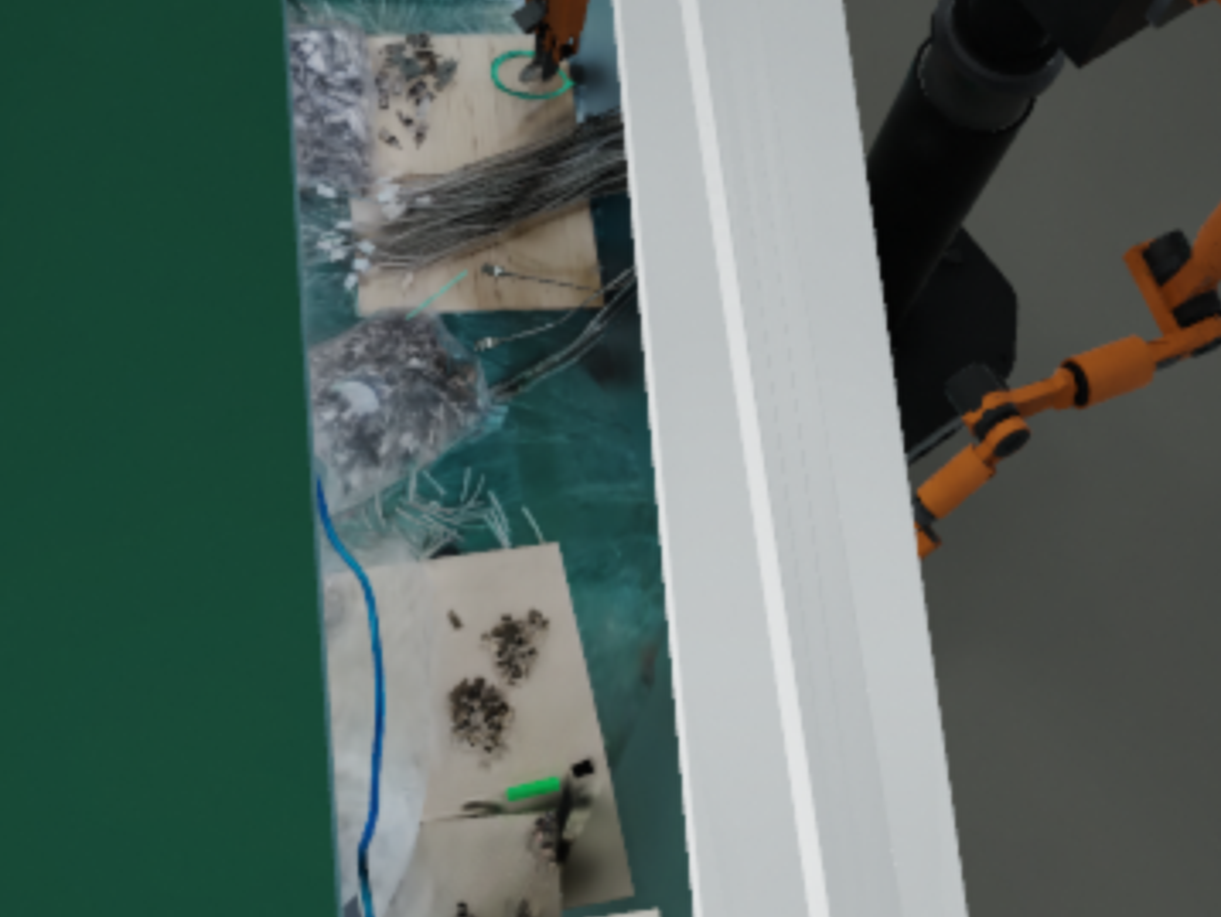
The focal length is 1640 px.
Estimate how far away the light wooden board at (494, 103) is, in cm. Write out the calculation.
Actual span ≈ 25.1 cm
Endpoints: (375, 114), (572, 96)
Span in the image = √((572 - 375)² + (114 - 96)²) = 198 px
Depth = focal length · actual span / span in the image = 1640 · 25.1 / 198 = 207.9 cm
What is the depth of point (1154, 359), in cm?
185.7
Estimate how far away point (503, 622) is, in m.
1.888
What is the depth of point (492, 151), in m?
2.080
